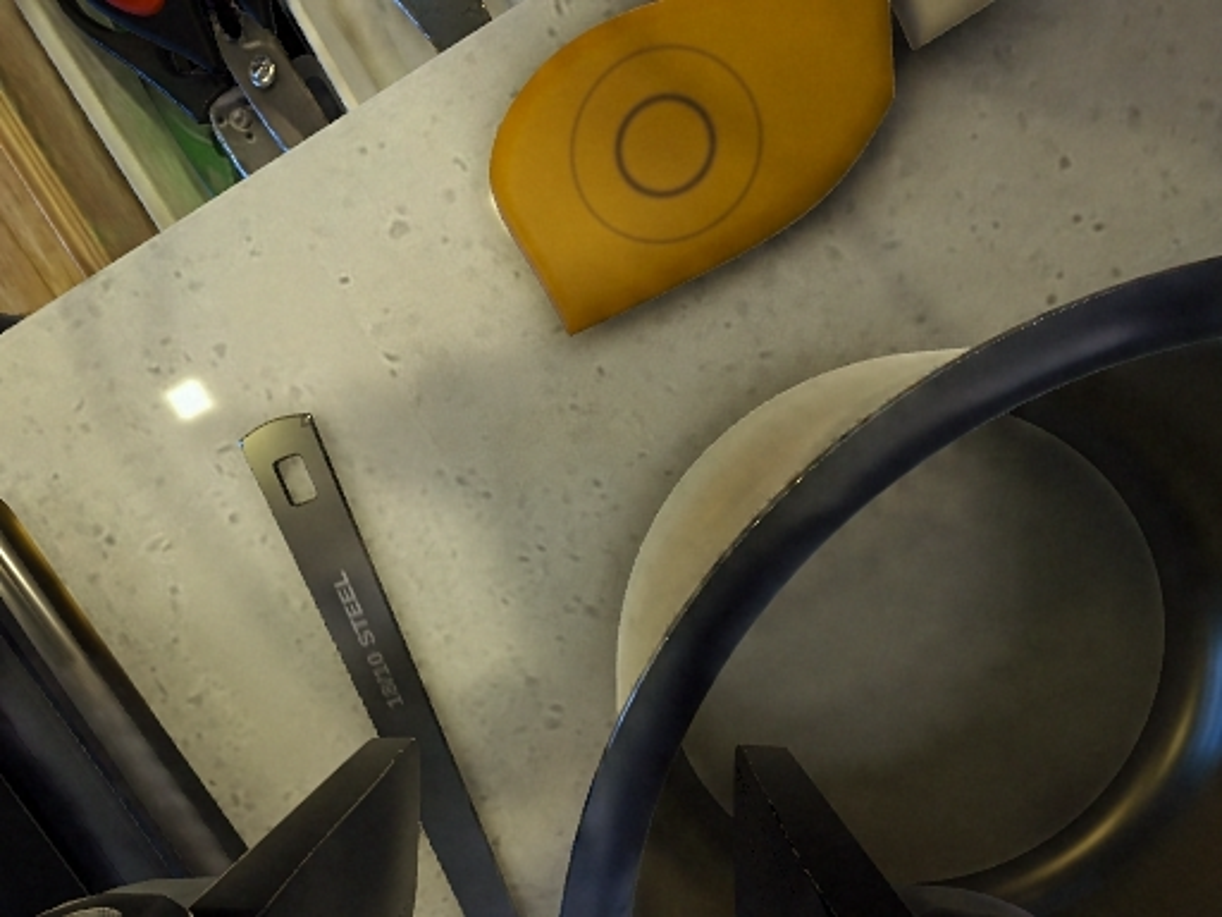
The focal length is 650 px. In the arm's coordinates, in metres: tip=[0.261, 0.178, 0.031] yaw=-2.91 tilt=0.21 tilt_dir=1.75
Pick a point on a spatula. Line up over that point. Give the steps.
Spatula: pixel (679, 185)
Where the gripper would land: (598, 583)
Gap right in the picture ~ 0.020 m
Gap up in the picture ~ 0.102 m
Picture right, in the arm's axes = (cos(yaw), sin(yaw)) = (cos(-2.91), sin(-2.91)) = (-0.973, -0.230)
Picture up, in the arm's axes = (-sin(yaw), cos(yaw)) = (0.230, -0.973)
Move = gap right * picture right + gap up * picture up = 0.020 * (-0.973, -0.230) + 0.102 * (0.230, -0.973) = (0.004, -0.104) m
Goal = tip + move = (0.261, 0.178) + (0.004, -0.104) = (0.265, 0.074) m
Distance to move = sqrt(0.004**2 + (-0.104)**2) = 0.104 m
Lined up before the move (within 0.02 m)? 0.104 >= 0.02, so no
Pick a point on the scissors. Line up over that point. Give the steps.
Scissors: pixel (244, 151)
Where the gripper would land: (598, 583)
Gap right in the picture ~ -0.153 m
Gap up in the picture ~ 0.152 m
Picture right, in the arm's axes = (cos(yaw), sin(yaw)) = (cos(-2.91), sin(-2.91)) = (-0.973, -0.230)
Picture up, in the arm's axes = (-sin(yaw), cos(yaw)) = (0.230, -0.973)
Move = gap right * picture right + gap up * picture up = -0.153 * (-0.973, -0.230) + 0.152 * (0.230, -0.973) = (0.184, -0.113) m
Goal = tip + move = (0.261, 0.178) + (0.184, -0.113) = (0.445, 0.065) m
Distance to move = sqrt(0.184**2 + (-0.113)**2) = 0.216 m
Lined up before the move (within 0.02 m)? 0.216 >= 0.02, so no
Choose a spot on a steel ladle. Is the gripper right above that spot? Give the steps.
Steel ladle: pixel (399, 691)
Where the gripper would land: (598, 583)
Gap right in the picture ~ -0.055 m
Gap up in the picture ~ -0.030 m
Picture right, in the arm's axes = (cos(yaw), sin(yaw)) = (cos(-2.91), sin(-2.91)) = (-0.973, -0.230)
Picture up, in the arm's axes = (-sin(yaw), cos(yaw)) = (0.230, -0.973)
Move = gap right * picture right + gap up * picture up = -0.055 * (-0.973, -0.230) + (-0.030) * (0.230, -0.973) = (0.047, 0.042) m
Goal = tip + move = (0.261, 0.178) + (0.047, 0.042) = (0.308, 0.220) m
Distance to move = sqrt(0.047**2 + 0.042**2) = 0.063 m
Lined up (within 0.02 m)? 0.063 >= 0.02, so no
